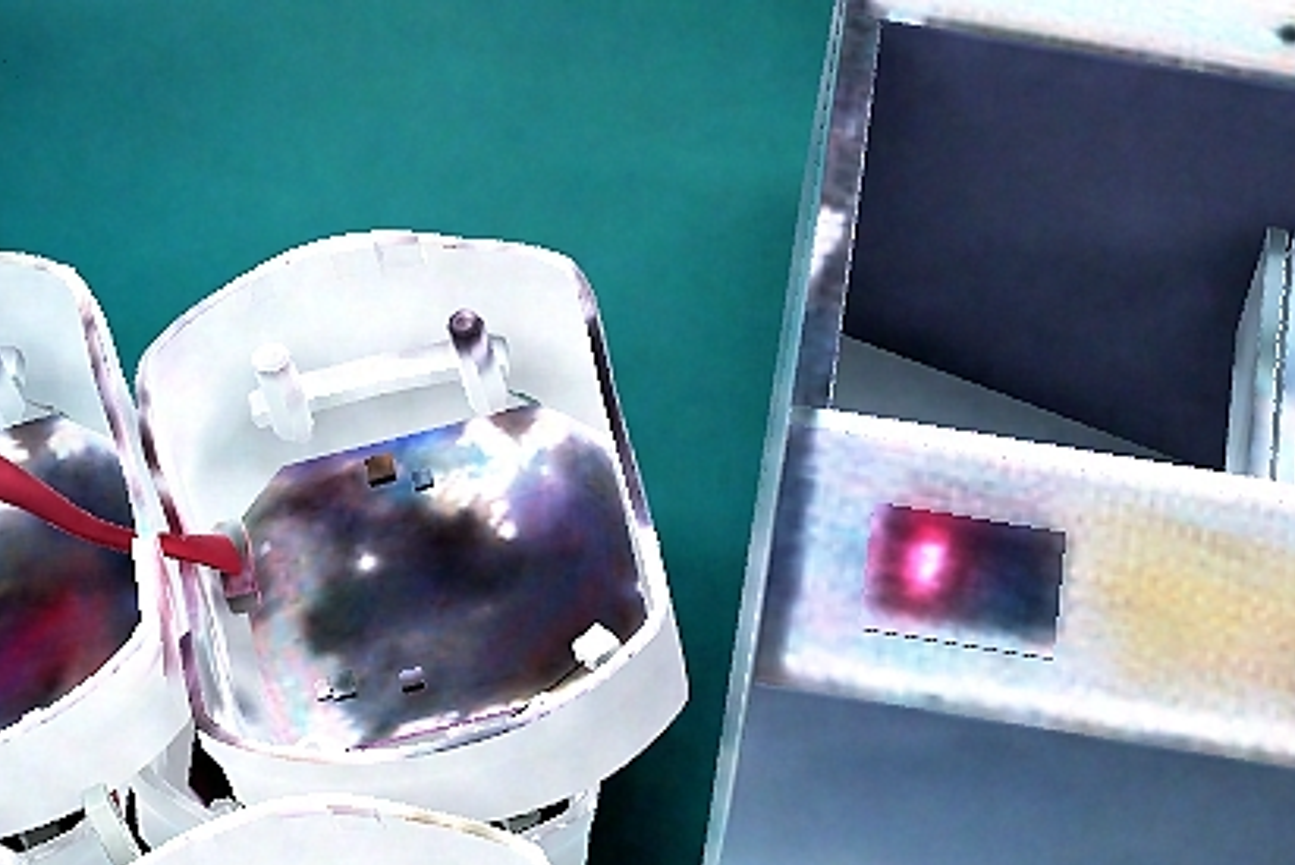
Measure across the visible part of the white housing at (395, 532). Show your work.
True span: about 6.6 cm
Endpoints: (179, 576), (641, 484)
Span in the image = sqrt((641 - 179)^2 + (576 - 484)^2) = 471 px
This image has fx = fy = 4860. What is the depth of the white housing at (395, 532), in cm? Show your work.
Distance from the camera = focal length * true span / span in the image = 4860 * 6.6 / 471 = 68.1 cm
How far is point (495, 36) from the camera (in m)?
0.796
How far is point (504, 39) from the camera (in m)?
0.796
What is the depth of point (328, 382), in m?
0.699
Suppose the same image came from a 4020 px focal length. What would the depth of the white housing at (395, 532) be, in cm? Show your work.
Distance from the camera = focal length * true span / span in the image = 4020 * 6.6 / 471 = 56.3 cm
